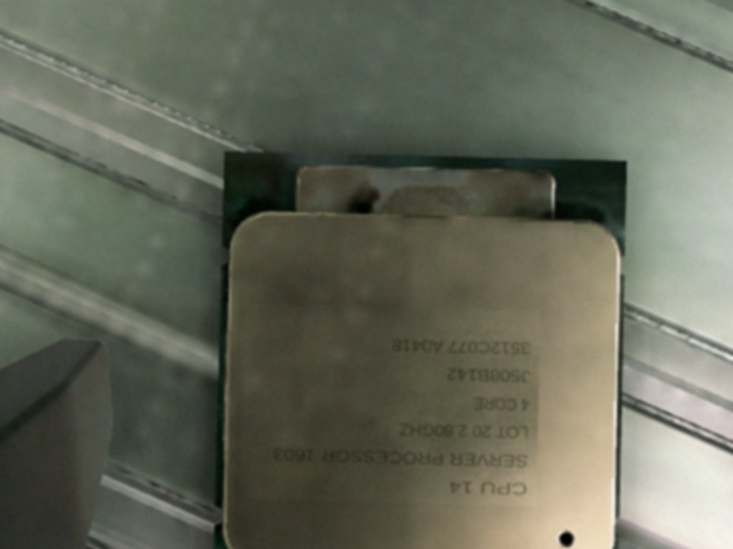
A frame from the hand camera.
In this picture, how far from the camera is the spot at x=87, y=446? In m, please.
Roughly 0.101 meters.

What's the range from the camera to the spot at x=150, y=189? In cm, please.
Estimated at 13.1 centimeters.

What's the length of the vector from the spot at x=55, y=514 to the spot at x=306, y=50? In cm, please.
About 6.2 centimeters.

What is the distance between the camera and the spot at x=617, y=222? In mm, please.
Estimated at 129 millimeters.

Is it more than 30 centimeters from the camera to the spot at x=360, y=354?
Nope.

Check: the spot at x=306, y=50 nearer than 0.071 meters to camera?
Nope.

